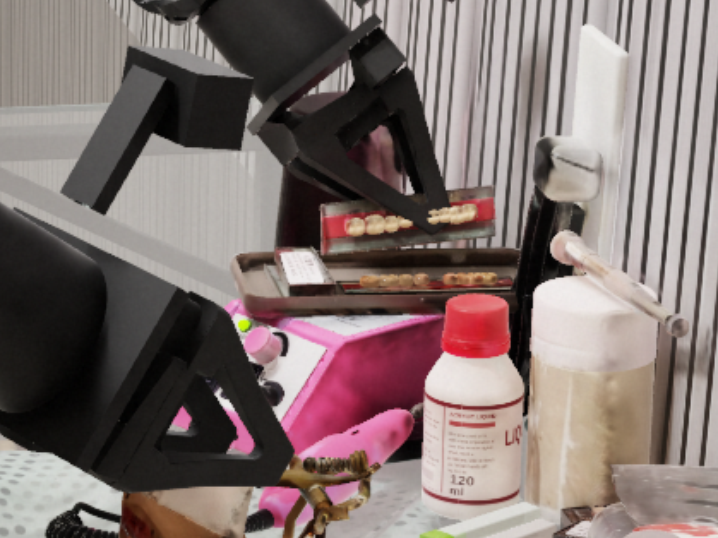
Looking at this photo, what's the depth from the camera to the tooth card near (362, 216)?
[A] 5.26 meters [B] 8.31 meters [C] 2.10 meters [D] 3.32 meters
C
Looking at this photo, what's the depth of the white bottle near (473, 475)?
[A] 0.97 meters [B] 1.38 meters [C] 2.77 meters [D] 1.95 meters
D
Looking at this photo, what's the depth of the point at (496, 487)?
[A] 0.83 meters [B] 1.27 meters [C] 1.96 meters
C
